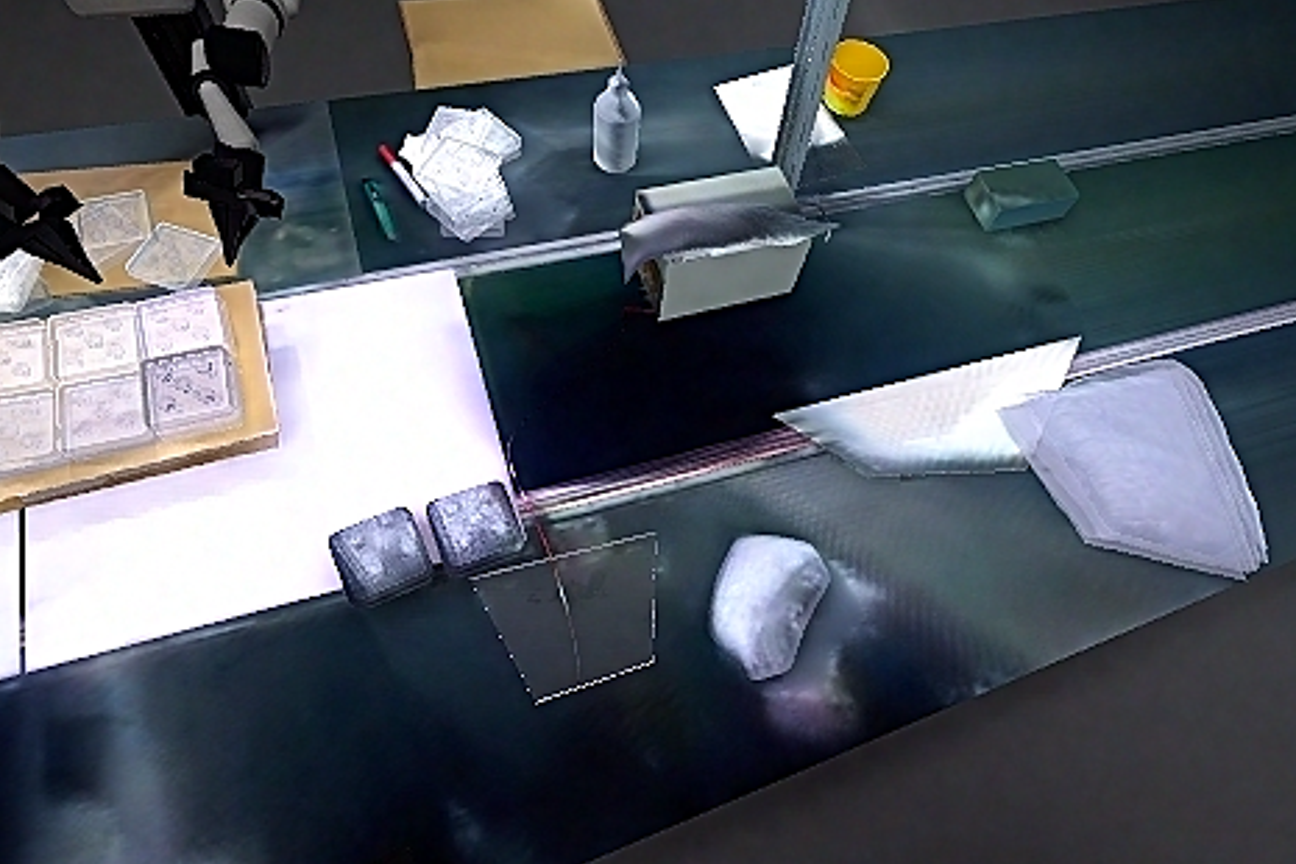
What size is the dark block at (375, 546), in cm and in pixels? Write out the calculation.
Physical size ≈ 11.3 cm
Endpoints: (365, 519), (395, 596)
Size in pixels = √((395 - 365)² + (596 - 519)²) = 83 px
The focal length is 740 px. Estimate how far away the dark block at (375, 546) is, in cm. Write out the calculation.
Distance = focal length · physical size / size in pixels = 740 · 11.3 / 83 = 100.7 cm
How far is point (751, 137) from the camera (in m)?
1.414
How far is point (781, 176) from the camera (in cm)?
118.7
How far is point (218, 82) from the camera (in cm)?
90.1
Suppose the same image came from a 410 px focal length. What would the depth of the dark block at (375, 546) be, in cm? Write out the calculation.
Distance = focal length · physical size / size in pixels = 410 · 11.3 / 83 = 55.8 cm
